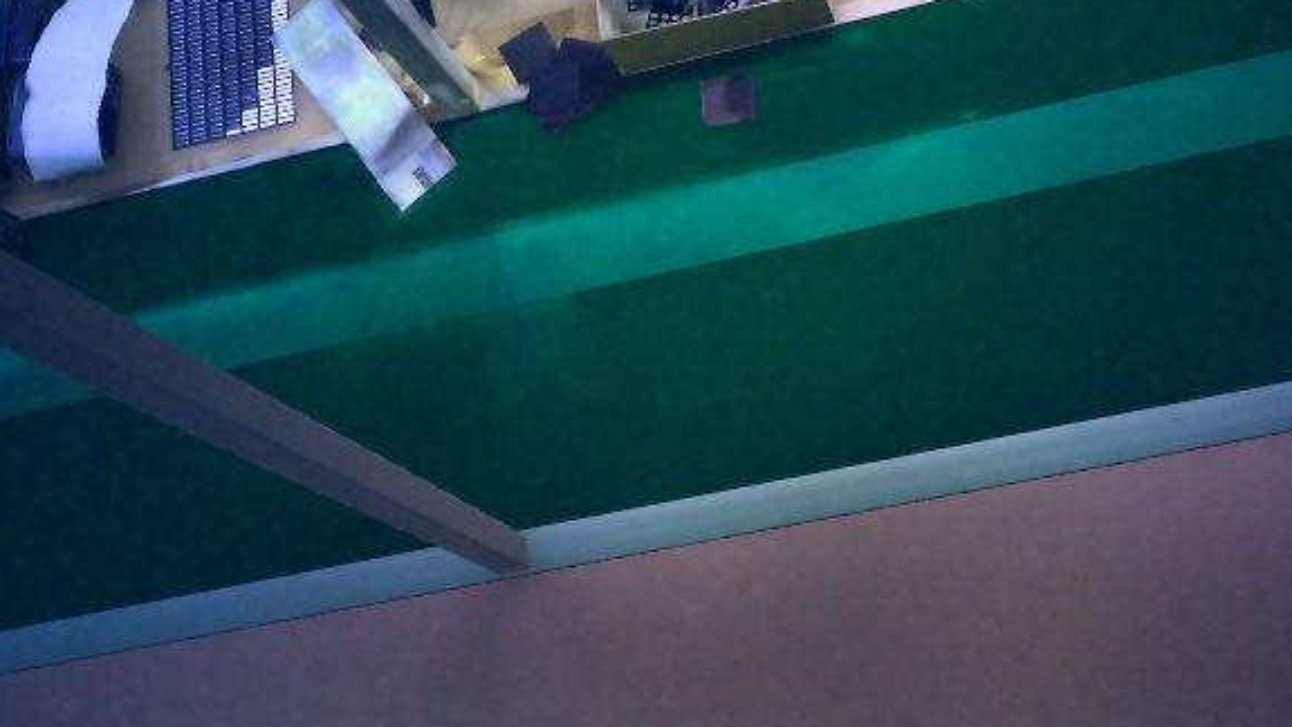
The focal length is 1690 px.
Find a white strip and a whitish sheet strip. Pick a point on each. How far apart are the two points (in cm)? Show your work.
White strip: at (59, 50), depth ≈ 186.6 cm
Whitish sheet strip: at (368, 93), depth ≈ 183.2 cm
Difference across the image ≈ 35.2 cm
Depth difference = 186.6 - 183.2 = 3.4 cm
Straight-line distance = √(difference across the image² + depth difference²) = √(35.2² + 3.4²) = 35.4 cm
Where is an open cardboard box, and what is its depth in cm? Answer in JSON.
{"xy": [743, 30], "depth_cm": 171.0}
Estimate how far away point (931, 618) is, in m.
1.536
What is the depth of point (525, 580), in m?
1.640
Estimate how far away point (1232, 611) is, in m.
1.476
